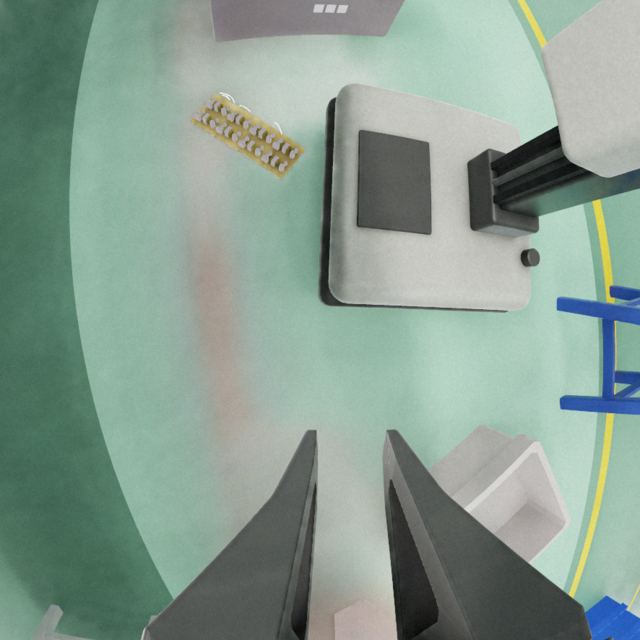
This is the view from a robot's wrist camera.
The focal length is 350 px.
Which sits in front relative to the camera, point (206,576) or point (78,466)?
Point (206,576)
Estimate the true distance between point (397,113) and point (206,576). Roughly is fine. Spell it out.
Seventy-five centimetres
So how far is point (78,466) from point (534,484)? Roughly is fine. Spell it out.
One hundred twenty-seven centimetres
